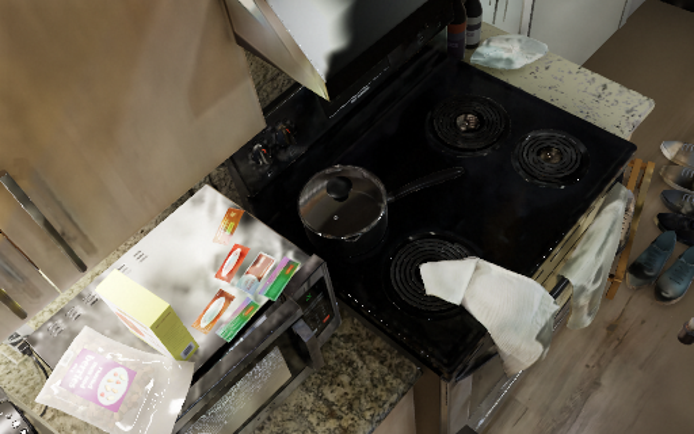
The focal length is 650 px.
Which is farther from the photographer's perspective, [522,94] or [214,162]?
[522,94]

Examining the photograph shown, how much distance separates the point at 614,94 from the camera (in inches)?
69.97

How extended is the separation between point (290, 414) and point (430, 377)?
30.6cm

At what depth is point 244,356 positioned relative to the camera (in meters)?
1.133

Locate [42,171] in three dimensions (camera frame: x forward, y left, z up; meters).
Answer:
(0.774, 0.364, 0.054)

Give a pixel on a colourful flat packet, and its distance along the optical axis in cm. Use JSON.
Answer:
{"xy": [246, 313], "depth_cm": 117.8}

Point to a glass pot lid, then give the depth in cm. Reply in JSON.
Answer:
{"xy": [347, 197], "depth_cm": 145.2}

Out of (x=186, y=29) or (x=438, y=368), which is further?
(x=438, y=368)

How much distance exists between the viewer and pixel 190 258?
1.267m

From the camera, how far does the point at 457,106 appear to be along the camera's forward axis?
5.640 ft

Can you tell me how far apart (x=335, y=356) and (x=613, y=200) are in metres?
0.772

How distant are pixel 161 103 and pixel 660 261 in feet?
6.747

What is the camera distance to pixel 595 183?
5.069 ft

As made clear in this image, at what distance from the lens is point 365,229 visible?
1.414m

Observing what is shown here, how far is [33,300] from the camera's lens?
870 millimetres

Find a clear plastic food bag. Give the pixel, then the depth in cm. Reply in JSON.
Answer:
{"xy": [133, 380], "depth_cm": 108.6}

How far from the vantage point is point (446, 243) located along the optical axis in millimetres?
1480

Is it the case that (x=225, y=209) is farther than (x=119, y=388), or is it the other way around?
(x=225, y=209)

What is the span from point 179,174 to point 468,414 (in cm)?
112.2

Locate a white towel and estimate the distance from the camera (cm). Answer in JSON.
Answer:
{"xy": [479, 281], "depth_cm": 140.0}

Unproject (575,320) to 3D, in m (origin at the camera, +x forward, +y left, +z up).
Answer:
(1.676, -0.591, -0.269)
